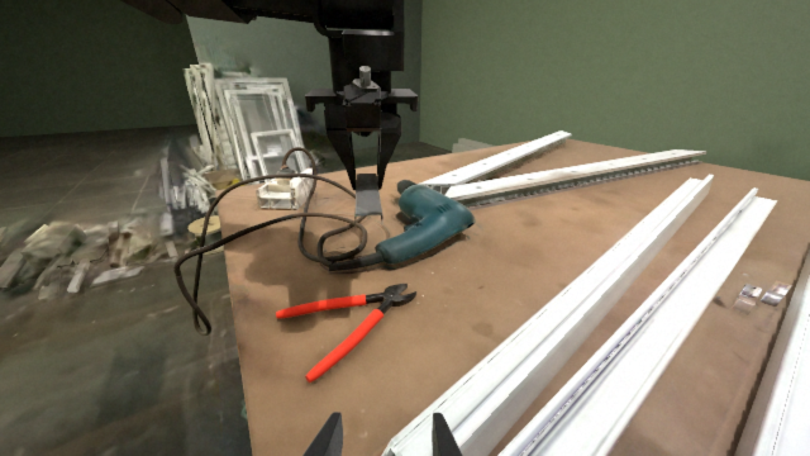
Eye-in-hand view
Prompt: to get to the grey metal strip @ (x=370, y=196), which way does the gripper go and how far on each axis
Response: 2.8cm to the left, 3.2cm up and 21.4cm forward

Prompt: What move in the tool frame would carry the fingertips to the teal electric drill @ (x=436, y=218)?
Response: 5.1cm to the right, 3.1cm down and 33.6cm forward

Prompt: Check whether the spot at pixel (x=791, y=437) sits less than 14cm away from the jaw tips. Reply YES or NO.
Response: NO

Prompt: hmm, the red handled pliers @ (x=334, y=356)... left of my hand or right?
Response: Left

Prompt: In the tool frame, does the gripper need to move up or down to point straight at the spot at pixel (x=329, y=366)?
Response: Down

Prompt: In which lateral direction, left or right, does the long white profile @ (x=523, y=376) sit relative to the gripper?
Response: Right

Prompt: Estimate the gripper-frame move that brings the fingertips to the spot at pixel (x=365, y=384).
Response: 2.7cm to the left, 10.2cm down and 11.3cm forward

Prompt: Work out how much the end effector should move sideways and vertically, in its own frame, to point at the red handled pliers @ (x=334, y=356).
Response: 5.5cm to the left and 9.0cm down

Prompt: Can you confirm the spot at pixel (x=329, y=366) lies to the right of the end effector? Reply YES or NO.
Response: NO

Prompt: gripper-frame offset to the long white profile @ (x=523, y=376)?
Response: 8.5cm to the right, 5.5cm down and 7.5cm forward

